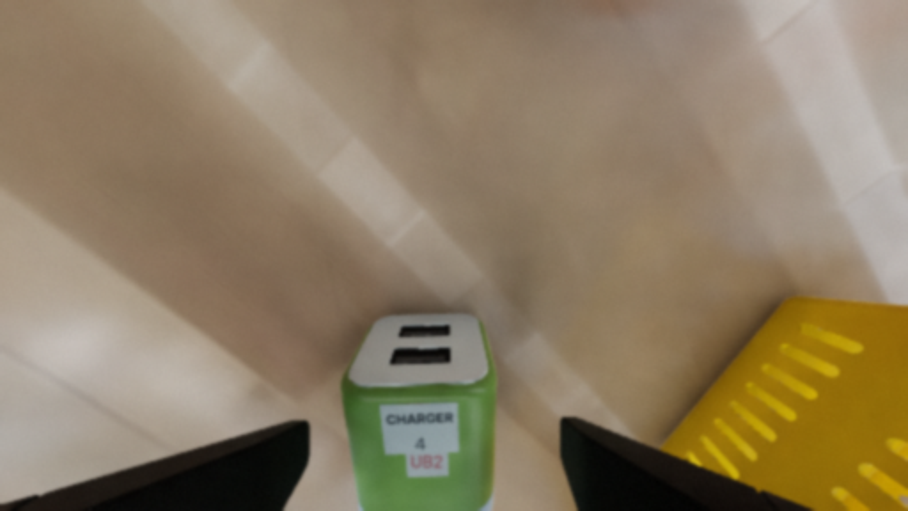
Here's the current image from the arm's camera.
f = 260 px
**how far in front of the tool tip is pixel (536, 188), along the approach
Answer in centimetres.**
Looks like 0.8cm.

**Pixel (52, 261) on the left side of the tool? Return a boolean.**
true

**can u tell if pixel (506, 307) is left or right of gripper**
I'm going with right.

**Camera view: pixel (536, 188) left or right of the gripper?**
Easy: right.

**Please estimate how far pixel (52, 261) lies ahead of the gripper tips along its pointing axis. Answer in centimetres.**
1.0cm or so.

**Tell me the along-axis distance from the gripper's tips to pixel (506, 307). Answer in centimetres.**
1.7cm from the fingertips.

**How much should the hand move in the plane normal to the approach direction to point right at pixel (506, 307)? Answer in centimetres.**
Move the gripper 2.3cm right and 2.8cm up.

